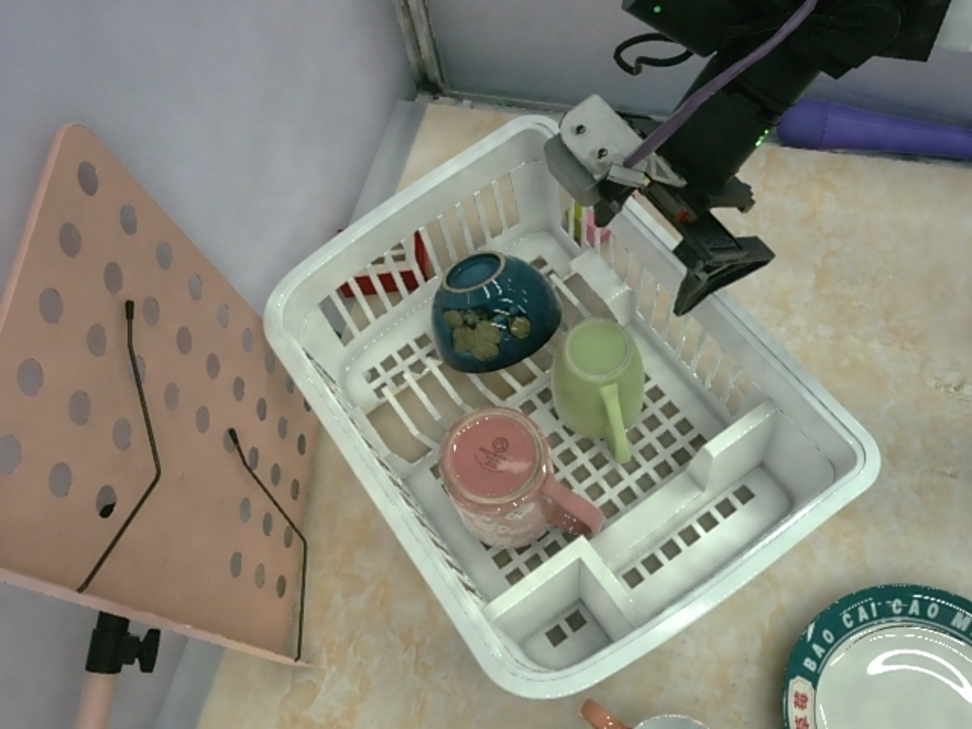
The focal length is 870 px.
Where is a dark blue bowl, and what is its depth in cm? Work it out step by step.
Position in the image: (492, 328)
Opposite edges: (432, 339), (548, 281)
Span in the image = √((548 − 432)² + (339 − 281)²) = 130 px
Real span ≈ 11.7 cm
Distance from the camera = focal length × real span / span in the image = 870 × 11.7 / 130 = 78.3 cm
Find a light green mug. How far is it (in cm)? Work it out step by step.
Position in the image: (602, 403)
Opposite edges: (551, 390), (643, 390)
Span in the image = 643 − 551 = 92 px
Real span ≈ 7.8 cm
Distance from the camera = focal length × real span / span in the image = 870 × 7.8 / 92 = 73.8 cm
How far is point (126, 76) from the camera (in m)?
0.575
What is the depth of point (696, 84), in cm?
53.0
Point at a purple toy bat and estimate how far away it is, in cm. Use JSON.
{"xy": [813, 120], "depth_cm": 92.0}
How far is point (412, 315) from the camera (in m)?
0.868
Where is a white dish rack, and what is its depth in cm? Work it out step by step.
Position in the image: (793, 474)
Opposite edges: (416, 180), (714, 607)
Span in the image = √((714 − 416)² + (607 − 180)²) = 521 px
Real span ≈ 42.9 cm
Distance from the camera = focal length × real span / span in the image = 870 × 42.9 / 521 = 71.6 cm
